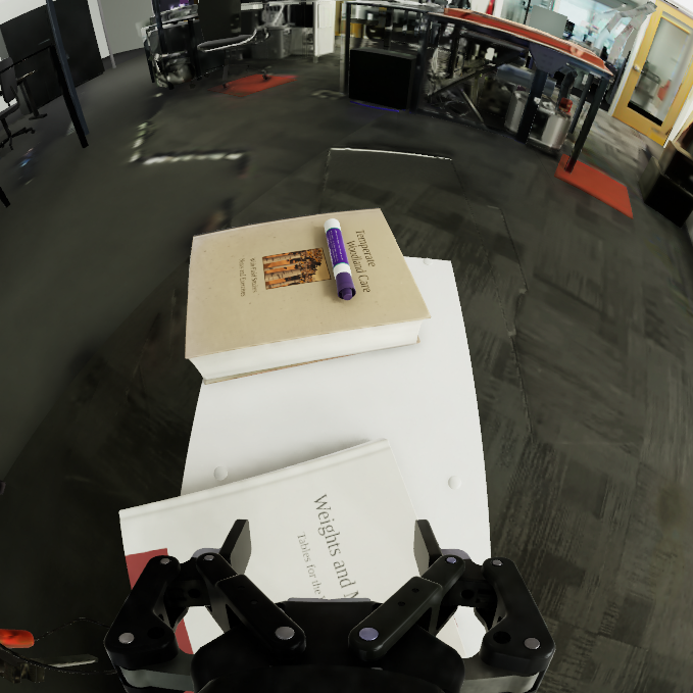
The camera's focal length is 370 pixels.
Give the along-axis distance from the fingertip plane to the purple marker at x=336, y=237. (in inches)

8.6 inches

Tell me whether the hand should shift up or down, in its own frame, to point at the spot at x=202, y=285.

up

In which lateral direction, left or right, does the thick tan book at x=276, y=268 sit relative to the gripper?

left

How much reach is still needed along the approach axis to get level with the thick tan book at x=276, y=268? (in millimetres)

215 millimetres

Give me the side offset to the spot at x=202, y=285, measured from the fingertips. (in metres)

left: 0.145 metres

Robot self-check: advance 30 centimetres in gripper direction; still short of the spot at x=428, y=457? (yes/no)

no

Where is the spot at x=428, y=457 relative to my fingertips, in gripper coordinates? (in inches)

right: 3.5 inches, down: 0.4 inches, forward: 6.0 inches

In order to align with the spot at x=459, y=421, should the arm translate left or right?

right

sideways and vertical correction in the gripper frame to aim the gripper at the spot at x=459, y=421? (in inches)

right: 5.0 inches, up: 0.8 inches

